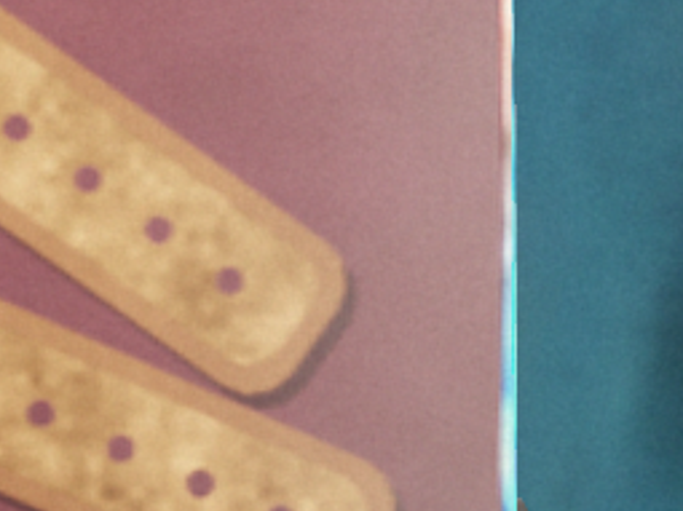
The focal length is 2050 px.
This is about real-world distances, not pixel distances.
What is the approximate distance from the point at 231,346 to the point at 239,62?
0.70 inches

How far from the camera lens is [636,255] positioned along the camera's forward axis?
0.842 ft

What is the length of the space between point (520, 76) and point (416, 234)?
12.2 centimetres

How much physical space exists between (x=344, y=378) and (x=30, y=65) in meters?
0.03

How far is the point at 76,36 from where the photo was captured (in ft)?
0.42

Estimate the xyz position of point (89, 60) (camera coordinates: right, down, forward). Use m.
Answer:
(-0.016, -0.012, 0.129)

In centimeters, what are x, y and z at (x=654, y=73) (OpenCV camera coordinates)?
(3.7, -2.2, 25.1)

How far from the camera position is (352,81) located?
0.427 feet

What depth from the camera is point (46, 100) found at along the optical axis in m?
0.13

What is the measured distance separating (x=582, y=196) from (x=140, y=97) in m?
0.13

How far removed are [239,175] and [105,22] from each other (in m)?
0.01

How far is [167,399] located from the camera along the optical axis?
12.9 centimetres

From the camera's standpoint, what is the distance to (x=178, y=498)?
128 mm

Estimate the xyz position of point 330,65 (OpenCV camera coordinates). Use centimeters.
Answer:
(-0.1, -1.2, 13.0)

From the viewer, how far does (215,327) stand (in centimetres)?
12.9

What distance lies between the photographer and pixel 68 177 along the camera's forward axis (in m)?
0.13

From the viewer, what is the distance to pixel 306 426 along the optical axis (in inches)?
5.09
